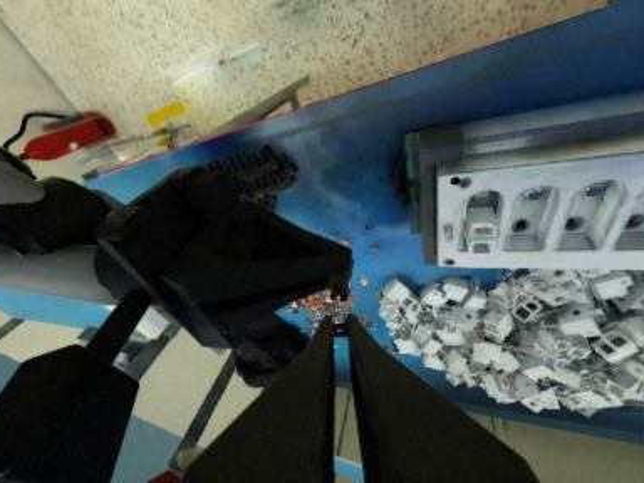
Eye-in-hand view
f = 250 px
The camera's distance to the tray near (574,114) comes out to 13.9 centimeters.
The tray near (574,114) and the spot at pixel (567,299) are 16.9 centimeters apart.
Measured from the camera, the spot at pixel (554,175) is 13.1 centimeters away.
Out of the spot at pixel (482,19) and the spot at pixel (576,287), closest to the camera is the spot at pixel (576,287).
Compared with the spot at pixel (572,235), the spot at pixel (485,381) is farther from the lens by 11.1 centimeters.
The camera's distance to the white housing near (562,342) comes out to 24.7 centimeters.
